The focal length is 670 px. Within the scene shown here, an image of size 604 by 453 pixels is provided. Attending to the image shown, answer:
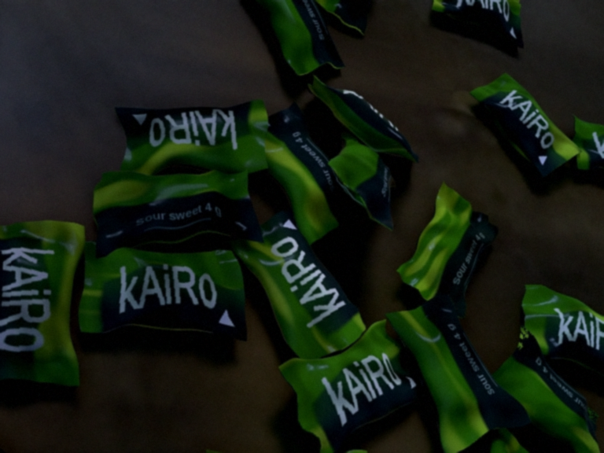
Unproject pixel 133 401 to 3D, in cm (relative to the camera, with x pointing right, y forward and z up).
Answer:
(-4.3, 17.2, -4.5)

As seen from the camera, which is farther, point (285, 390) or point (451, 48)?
point (451, 48)

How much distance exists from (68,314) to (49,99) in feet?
0.23

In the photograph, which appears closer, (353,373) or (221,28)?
(353,373)

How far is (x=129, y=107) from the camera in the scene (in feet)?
0.67

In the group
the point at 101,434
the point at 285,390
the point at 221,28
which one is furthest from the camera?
the point at 221,28

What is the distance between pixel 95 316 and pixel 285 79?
10.9cm

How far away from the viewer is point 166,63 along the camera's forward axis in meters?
0.22

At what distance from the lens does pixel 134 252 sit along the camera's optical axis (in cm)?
17.9

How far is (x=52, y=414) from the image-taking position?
0.537 ft

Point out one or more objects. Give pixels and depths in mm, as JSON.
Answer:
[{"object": "green candy", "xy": [447, 260], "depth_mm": 213}]

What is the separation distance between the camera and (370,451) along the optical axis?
0.622 ft

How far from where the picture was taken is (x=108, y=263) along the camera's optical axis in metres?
0.18

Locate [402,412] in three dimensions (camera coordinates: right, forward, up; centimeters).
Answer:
(2.9, 19.8, -5.5)

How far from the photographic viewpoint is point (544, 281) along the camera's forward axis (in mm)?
240

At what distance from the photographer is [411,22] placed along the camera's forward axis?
0.27m

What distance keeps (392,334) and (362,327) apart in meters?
0.02

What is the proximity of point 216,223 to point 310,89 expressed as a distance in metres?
0.06
